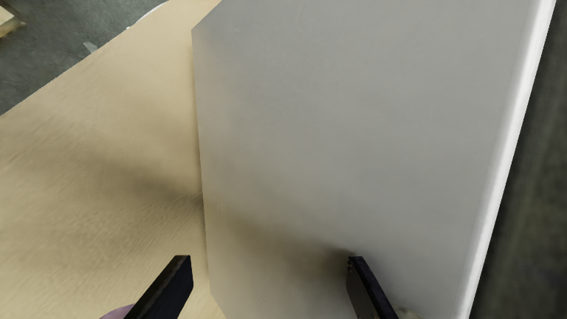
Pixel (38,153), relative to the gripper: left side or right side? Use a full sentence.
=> Horizontally, pixel (38,153) is offset from the gripper to the left.
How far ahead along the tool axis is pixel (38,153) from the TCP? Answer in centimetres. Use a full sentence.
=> Counting only the direction the gripper points, pixel (38,153) is ahead of the jaw tips by 8.3 centimetres.
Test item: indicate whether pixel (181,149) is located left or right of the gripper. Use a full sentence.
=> Pixel (181,149) lies to the gripper's left.
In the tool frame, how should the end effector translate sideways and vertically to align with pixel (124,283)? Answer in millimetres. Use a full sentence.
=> The alignment correction needed for pixel (124,283) in the end effector's frame is 209 millimetres to the left and 138 millimetres down.
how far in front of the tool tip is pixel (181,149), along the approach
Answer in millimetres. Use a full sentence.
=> The along-axis distance from the fingertips to pixel (181,149) works out to 174 millimetres.
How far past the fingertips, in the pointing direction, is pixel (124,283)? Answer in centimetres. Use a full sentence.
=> Counting only the direction the gripper points, pixel (124,283) is ahead of the jaw tips by 11.2 centimetres.
